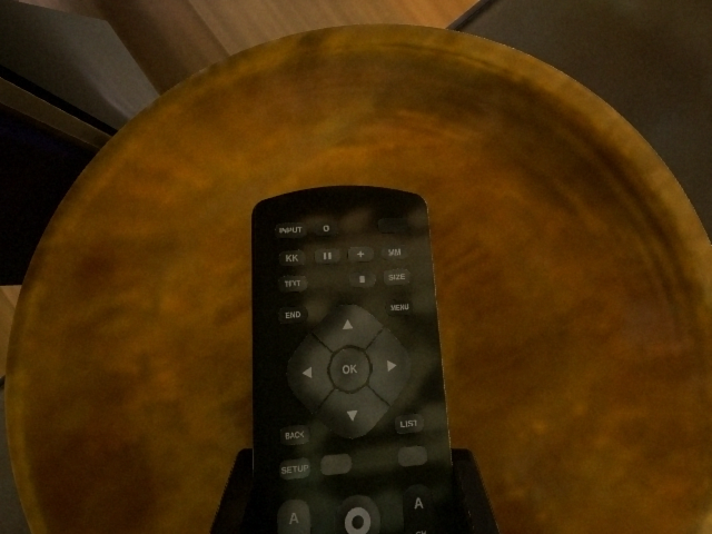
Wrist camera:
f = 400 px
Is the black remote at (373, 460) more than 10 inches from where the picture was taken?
Nope
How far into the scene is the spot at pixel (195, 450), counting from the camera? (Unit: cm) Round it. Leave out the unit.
23
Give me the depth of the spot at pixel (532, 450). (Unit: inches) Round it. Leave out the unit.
9
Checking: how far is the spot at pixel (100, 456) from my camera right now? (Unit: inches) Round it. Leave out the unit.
7
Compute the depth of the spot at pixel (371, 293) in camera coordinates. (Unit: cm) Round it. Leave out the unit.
12
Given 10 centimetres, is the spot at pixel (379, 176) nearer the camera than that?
Nope
